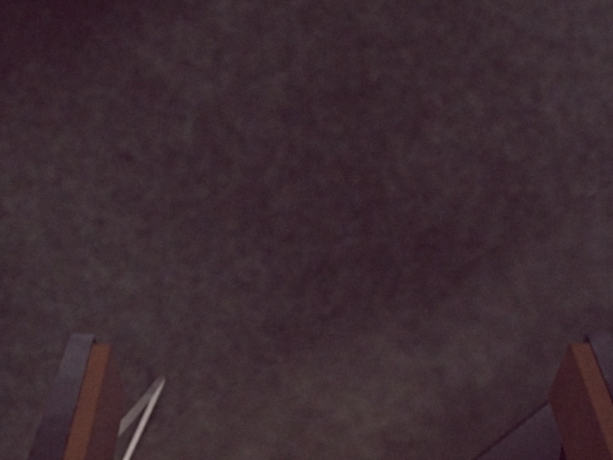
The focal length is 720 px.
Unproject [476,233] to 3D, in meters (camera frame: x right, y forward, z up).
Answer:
(0.200, 0.850, -0.005)

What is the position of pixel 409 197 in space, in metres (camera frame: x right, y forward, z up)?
(0.121, 0.847, 0.037)

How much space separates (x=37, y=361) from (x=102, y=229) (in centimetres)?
17.7

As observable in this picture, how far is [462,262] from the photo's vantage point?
85.1cm

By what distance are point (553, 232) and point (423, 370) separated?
225 mm

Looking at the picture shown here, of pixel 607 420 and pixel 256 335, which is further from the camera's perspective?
pixel 256 335

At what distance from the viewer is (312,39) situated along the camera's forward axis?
83.9 cm

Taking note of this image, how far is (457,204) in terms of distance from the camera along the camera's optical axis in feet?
2.784

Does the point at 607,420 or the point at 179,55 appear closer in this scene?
the point at 607,420

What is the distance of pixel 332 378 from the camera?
853mm

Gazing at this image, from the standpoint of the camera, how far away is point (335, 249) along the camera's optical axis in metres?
0.847

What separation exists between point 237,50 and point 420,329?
39.0 cm

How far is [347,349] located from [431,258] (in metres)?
0.147

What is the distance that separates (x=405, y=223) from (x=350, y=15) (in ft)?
0.819

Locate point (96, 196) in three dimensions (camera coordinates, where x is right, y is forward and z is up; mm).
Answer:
(-247, 839, 40)

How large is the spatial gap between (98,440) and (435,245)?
2.513 ft

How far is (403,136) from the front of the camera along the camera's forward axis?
0.845m

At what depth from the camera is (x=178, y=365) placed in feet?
2.779

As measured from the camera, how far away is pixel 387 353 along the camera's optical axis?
0.853m

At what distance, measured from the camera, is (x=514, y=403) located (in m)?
0.858
